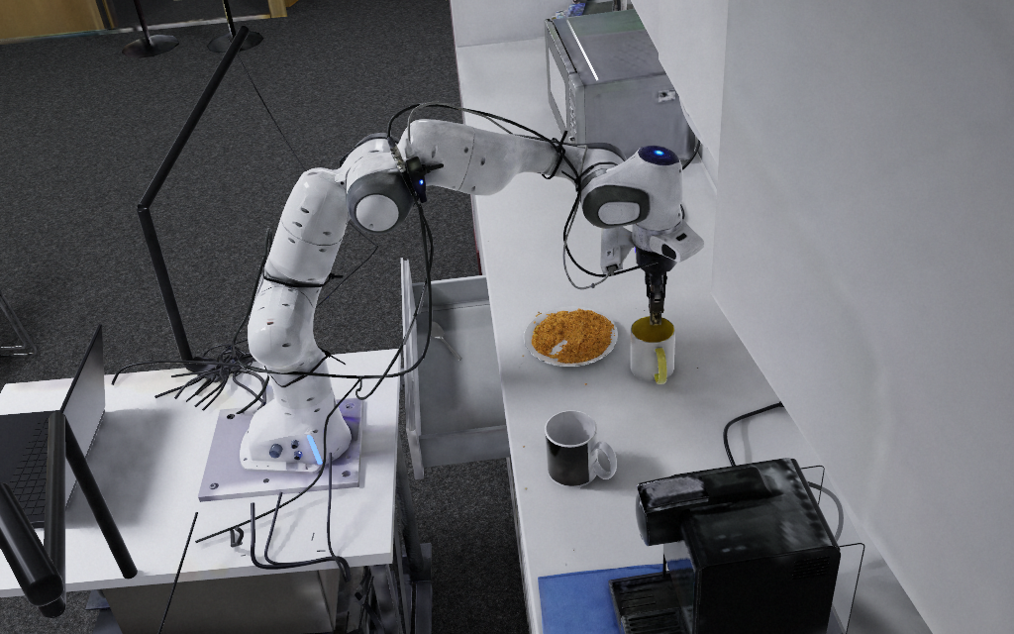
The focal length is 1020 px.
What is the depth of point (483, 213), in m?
2.46
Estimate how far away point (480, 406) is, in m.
2.21
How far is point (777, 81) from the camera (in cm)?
82.2
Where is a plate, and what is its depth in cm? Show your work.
Location: (562, 347)
Opposite edges: (524, 336), (617, 336)
Size in pixels = 617 - 524 = 93 px
Actual size ≈ 18.7 cm
Depth = focal length * actual size / size in pixels = 1020 * 18.7 / 93 = 205.1 cm
